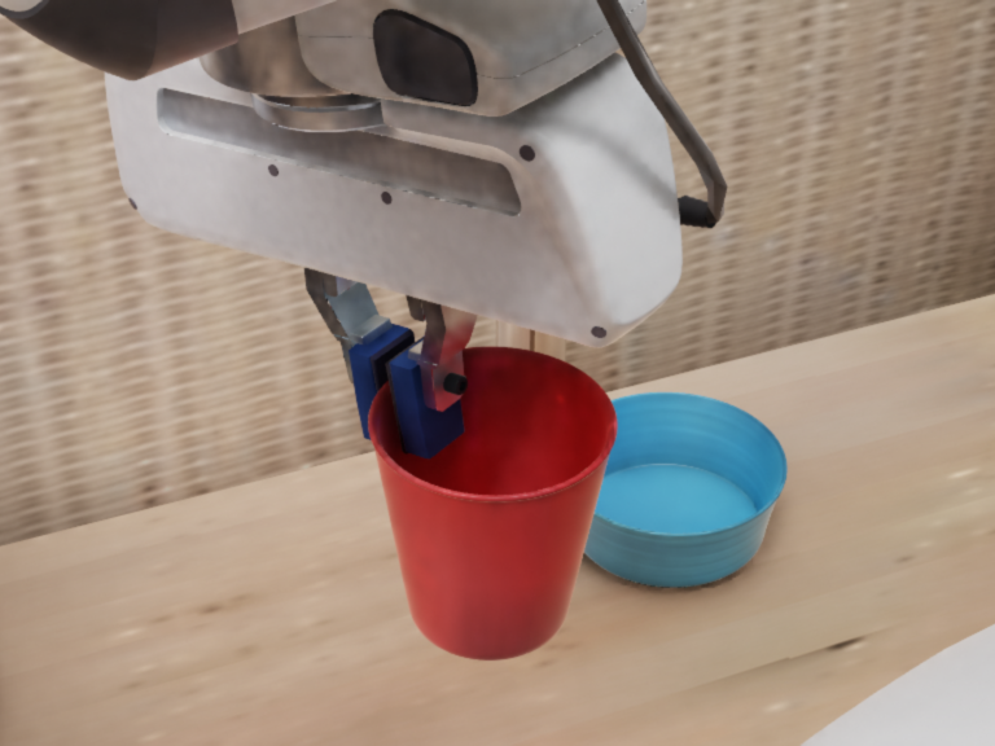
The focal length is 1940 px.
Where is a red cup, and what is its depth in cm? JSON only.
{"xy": [522, 452], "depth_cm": 65.2}
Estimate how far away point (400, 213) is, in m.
0.561
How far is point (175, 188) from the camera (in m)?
0.619
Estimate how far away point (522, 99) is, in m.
0.499
